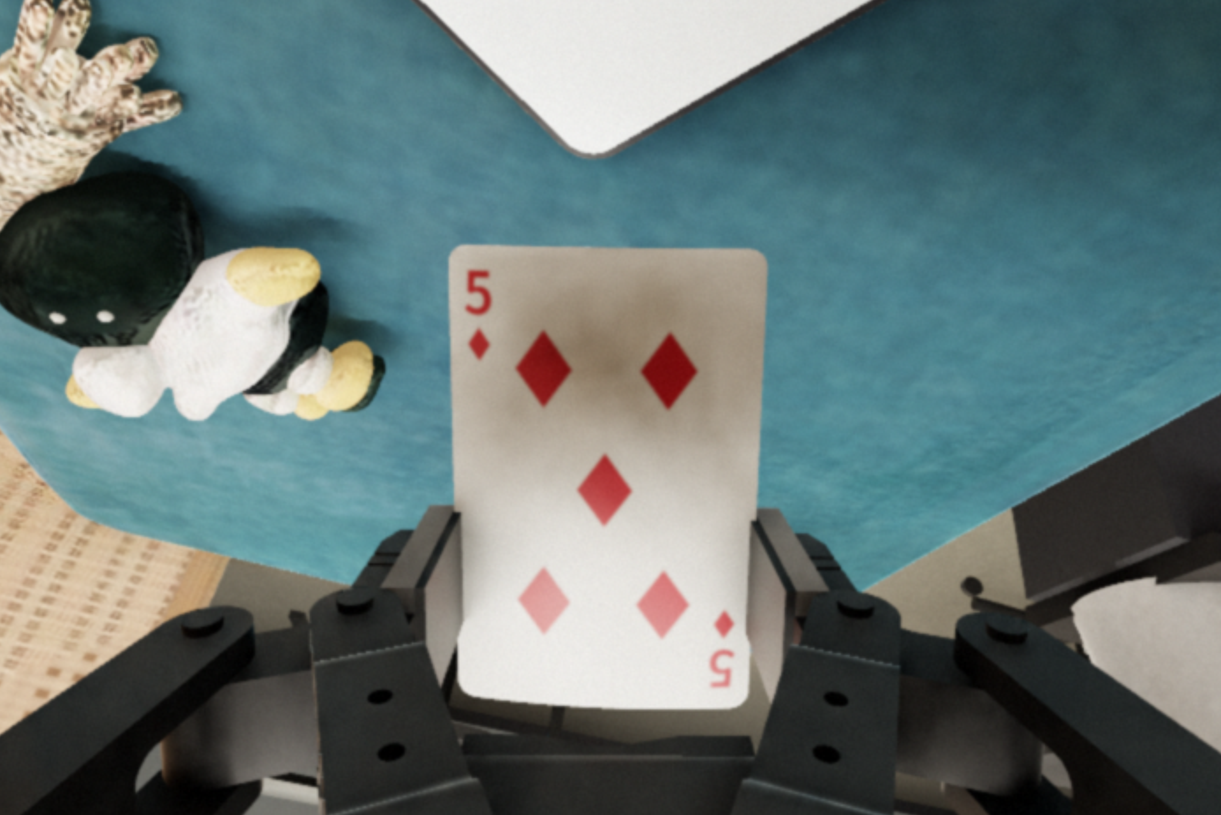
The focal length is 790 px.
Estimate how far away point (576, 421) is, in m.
0.139
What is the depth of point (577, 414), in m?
0.139
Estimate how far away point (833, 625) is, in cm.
10.5
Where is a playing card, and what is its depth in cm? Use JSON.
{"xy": [570, 562], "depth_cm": 14.4}
